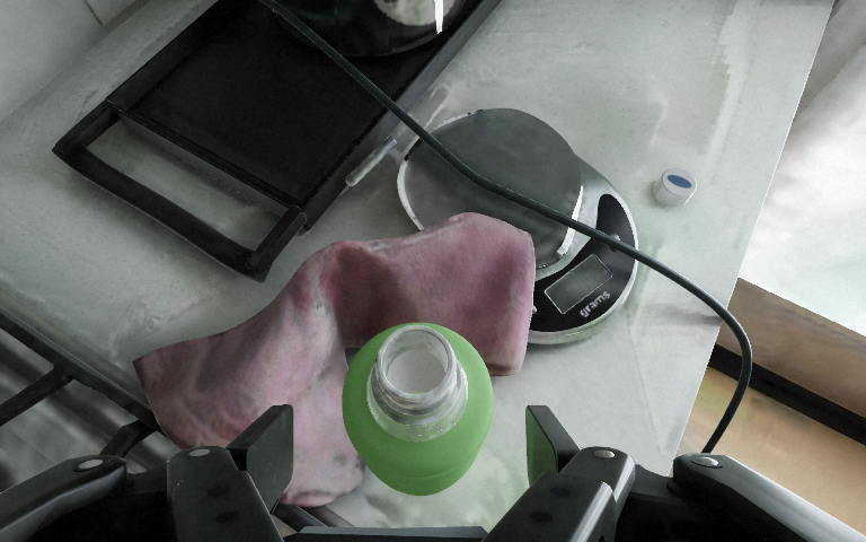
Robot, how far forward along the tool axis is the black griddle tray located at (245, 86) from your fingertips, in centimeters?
about 32.3 centimeters
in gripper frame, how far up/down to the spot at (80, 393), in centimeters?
4.6 centimeters down
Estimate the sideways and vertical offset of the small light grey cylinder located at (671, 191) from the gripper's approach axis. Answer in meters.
0.203 meters to the right, 0.102 meters up
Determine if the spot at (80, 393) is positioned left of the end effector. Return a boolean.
true
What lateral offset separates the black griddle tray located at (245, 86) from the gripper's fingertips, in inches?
6.5 inches to the left
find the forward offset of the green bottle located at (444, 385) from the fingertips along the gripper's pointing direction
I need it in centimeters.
about 1.2 centimeters
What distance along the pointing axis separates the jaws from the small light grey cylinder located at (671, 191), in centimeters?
about 27.4 centimeters
